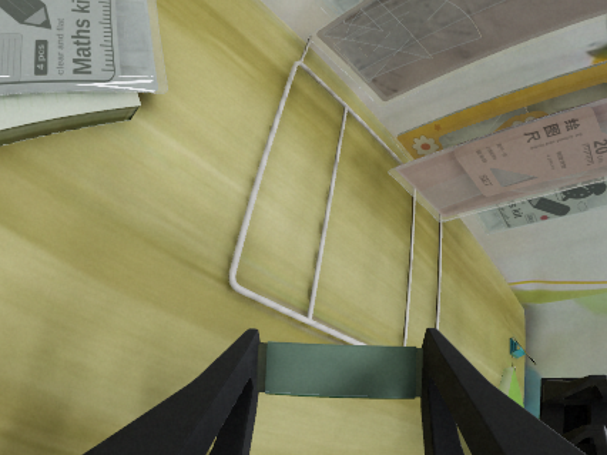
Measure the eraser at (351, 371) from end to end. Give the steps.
Physical span ~ 4.9 cm
Edges: (256, 367), (421, 374)
Span in pixels = sqrt((421 - 256)**2 + (374 - 367)**2) = 165 px
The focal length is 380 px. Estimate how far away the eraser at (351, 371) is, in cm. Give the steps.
Distance from the camera = focal length * physical span / span in pixels = 380 * 4.9 / 165 = 11.3 cm
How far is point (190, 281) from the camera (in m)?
0.197
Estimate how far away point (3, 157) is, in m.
0.126
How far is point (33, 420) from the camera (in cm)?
12.2
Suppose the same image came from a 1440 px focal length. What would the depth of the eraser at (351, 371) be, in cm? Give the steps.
Distance from the camera = focal length * physical span / span in pixels = 1440 * 4.9 / 165 = 42.8 cm
